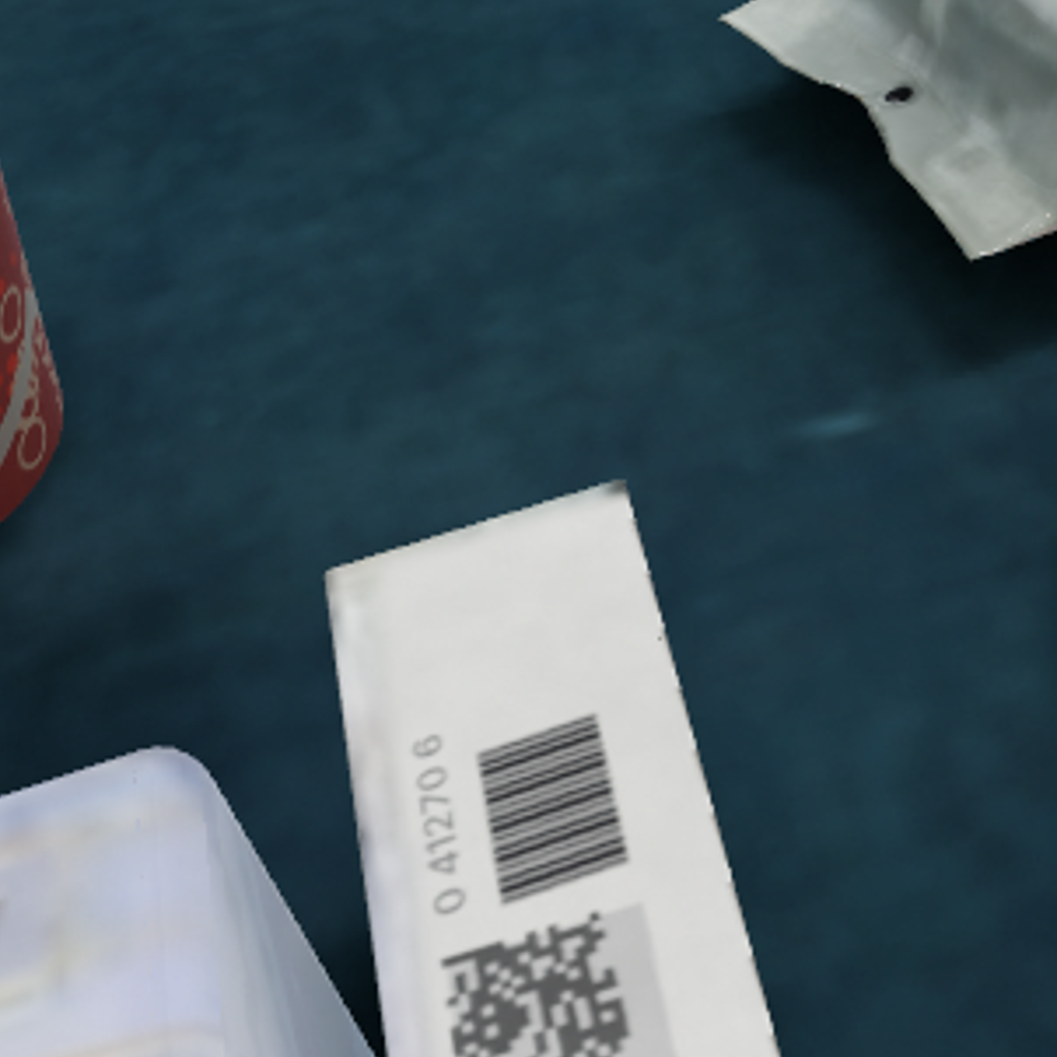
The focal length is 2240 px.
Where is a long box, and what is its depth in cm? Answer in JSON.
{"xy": [547, 775], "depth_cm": 30.7}
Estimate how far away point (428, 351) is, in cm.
49.3
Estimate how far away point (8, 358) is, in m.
0.461
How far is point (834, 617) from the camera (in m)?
0.417
